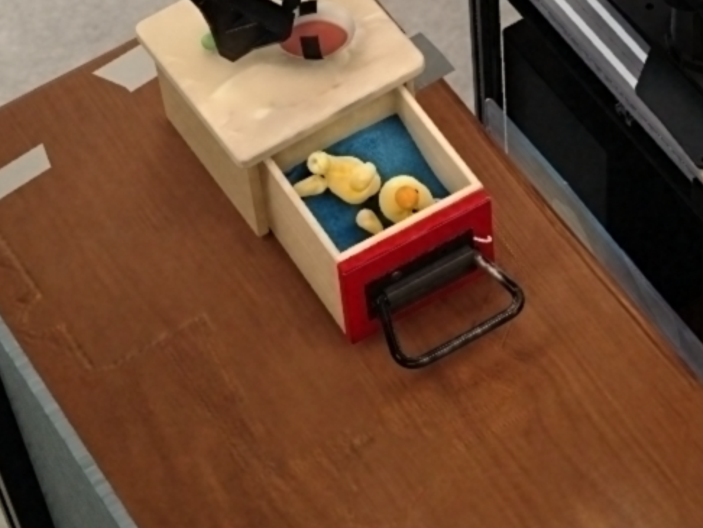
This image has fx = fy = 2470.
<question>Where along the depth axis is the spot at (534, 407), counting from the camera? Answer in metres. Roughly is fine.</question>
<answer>1.6</answer>
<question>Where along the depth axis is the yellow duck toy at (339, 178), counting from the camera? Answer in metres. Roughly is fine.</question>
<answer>1.7</answer>
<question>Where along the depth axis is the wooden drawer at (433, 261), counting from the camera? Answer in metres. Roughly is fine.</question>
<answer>1.7</answer>
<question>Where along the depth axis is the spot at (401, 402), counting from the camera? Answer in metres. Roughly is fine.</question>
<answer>1.7</answer>
